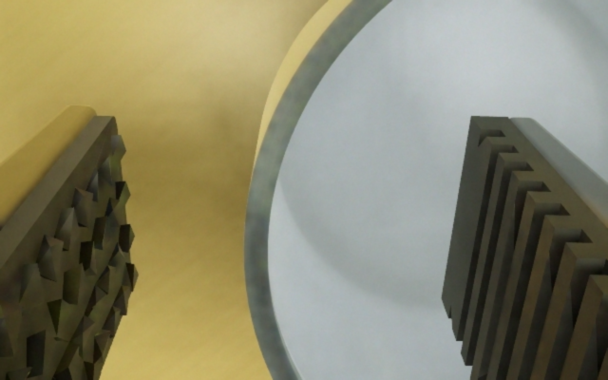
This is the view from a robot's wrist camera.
Work out how far the spot at pixel [490, 49] is from the camera's viewpoint. Tell me briefly.
The depth is 0.151 m.
The spot at pixel [187, 238] — depth? Tell me briefly.
I'd say 0.169 m.
How far off is the spot at pixel [466, 191] from whoever took this picture? Tell me briefly.
I'd say 0.068 m.
How far from the camera would you say the spot at pixel [450, 40] is? Tell me briefly.
The depth is 0.151 m.
Looking at this photo, what's the depth of the spot at pixel [265, 150]? Tell me briefly.
Around 0.069 m.
camera to the spot at pixel [3, 56] distance pls
Tell me briefly.
Roughly 0.160 m.
How far from the camera would you say the spot at pixel [587, 41] is? Tell me briefly.
I'd estimate 0.148 m.
In the actual world, the spot at pixel [466, 191] is how far from the spot at pixel [265, 150]? Tell me briefly.
Close to 0.022 m.
